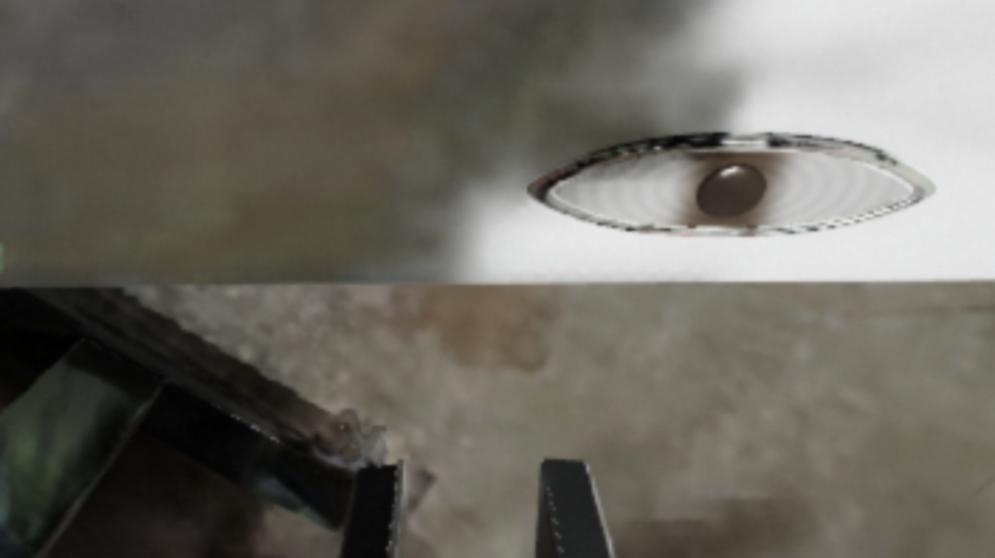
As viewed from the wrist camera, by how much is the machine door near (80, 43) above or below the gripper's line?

The machine door is 4.4 cm up.

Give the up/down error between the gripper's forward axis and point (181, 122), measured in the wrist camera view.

Offset is 2.3 cm up.

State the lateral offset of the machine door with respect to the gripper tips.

Best guess: 8.4 cm left.

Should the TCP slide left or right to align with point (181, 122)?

For point (181, 122), it's left.

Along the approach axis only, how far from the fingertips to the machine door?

Around 10.6 cm forward.

